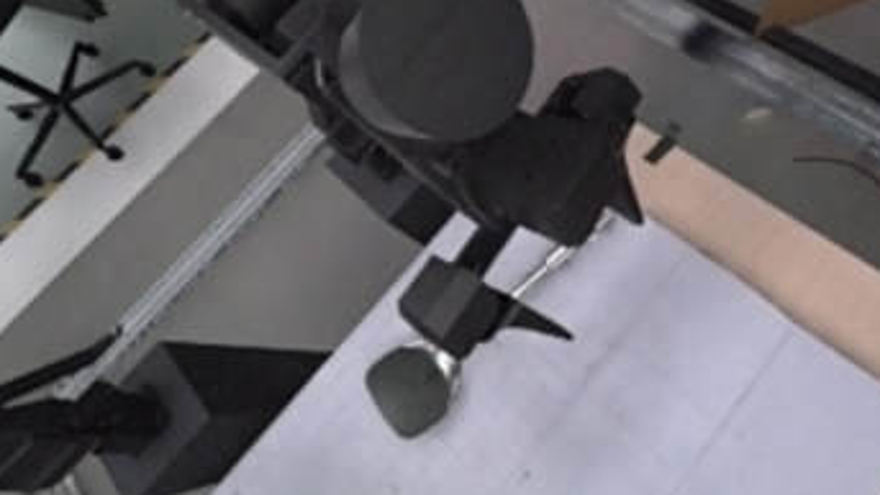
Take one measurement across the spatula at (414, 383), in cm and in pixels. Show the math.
Real size ≈ 9.7 cm
Edges: (384, 353), (446, 415)
Apparent size = √((446 − 384)² + (415 − 353)²) = 88 px
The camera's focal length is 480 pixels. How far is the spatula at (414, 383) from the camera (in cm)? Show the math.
Depth = focal length × real size / apparent size = 480 × 9.7 / 88 = 52.9 cm
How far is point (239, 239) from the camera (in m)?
1.472
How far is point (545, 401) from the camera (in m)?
0.517
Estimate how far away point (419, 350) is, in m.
0.557
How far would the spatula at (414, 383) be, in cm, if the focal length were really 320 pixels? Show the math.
Depth = focal length × real size / apparent size = 320 × 9.7 / 88 = 35.3 cm
